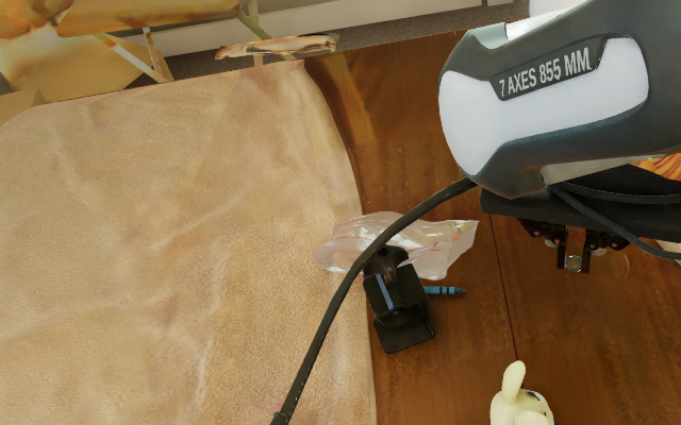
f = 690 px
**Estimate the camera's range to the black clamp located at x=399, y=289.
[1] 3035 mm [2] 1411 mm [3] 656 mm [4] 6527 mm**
[3]

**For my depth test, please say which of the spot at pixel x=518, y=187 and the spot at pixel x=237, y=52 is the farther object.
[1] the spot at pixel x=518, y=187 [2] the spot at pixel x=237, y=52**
[2]

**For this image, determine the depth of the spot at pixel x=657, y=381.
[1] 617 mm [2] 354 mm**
[1]

